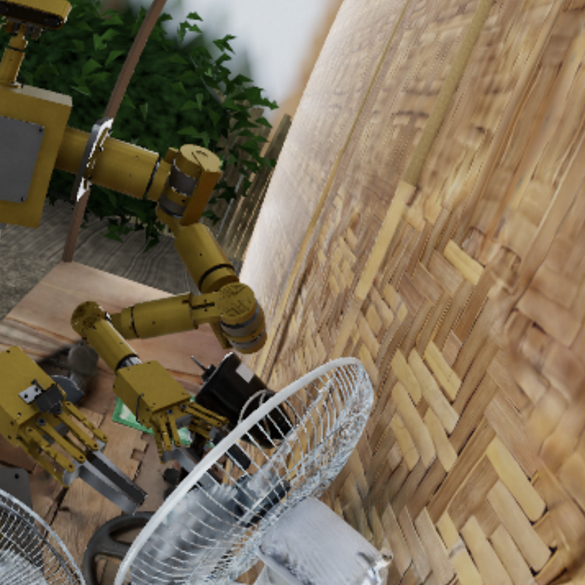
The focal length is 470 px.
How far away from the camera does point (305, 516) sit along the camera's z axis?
536mm

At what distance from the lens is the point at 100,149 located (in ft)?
2.813

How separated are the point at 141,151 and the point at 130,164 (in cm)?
4.1

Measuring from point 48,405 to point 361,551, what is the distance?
0.407m

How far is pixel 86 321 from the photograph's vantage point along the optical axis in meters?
0.766

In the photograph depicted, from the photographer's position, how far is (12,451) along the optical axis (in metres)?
1.524

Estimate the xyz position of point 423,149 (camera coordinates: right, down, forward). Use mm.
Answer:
(228, -261, 796)

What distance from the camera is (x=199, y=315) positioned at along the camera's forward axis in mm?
796

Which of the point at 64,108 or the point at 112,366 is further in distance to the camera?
the point at 64,108

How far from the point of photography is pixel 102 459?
459mm

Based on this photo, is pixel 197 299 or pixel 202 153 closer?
pixel 197 299

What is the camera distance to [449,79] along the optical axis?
2.473 feet

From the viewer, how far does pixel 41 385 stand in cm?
48.1

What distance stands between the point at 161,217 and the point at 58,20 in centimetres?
47.1

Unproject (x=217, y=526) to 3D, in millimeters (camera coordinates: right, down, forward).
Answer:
(-108, 300, 555)

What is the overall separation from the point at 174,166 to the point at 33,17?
0.430m

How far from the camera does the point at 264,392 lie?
1019mm

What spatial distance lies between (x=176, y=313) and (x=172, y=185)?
31.0 centimetres

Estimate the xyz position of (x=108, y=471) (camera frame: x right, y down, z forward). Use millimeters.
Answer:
(-203, 183, 453)

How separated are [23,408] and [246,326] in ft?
1.421

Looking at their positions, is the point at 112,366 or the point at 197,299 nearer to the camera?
the point at 112,366
